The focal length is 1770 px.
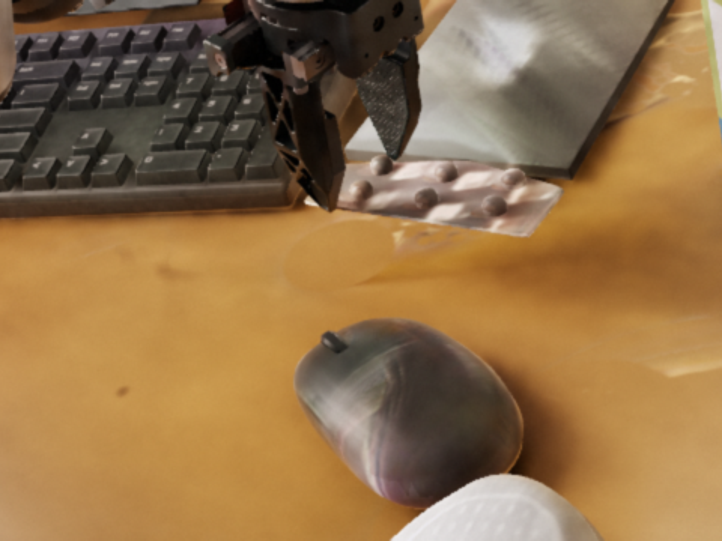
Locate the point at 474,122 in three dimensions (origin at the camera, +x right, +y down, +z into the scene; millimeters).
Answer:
(50, -66, 785)

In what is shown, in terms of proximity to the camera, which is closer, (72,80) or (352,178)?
(352,178)

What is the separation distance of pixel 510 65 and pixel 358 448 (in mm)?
276

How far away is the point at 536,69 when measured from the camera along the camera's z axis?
0.81 metres

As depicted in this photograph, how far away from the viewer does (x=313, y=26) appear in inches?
24.24

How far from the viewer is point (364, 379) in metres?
0.62

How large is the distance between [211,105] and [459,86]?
0.12 meters

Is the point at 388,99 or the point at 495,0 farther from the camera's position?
the point at 495,0

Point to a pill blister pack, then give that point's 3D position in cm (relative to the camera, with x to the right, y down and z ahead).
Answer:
(412, 188), at (2.0, -3.2, 68.8)

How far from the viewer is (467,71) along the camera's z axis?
824 mm

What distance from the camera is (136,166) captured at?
82.3 cm

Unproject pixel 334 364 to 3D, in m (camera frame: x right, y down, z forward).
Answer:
(-0.010, 0.034, 0.641)

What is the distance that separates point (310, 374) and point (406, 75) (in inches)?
4.74

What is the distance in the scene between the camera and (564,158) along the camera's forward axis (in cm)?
74.6

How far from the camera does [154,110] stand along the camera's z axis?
2.793ft

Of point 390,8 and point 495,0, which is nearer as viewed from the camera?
point 390,8

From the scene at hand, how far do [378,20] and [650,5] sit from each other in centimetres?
25.8

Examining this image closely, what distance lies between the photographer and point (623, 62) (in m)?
0.80

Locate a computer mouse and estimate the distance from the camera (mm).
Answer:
(385, 430), 602 mm
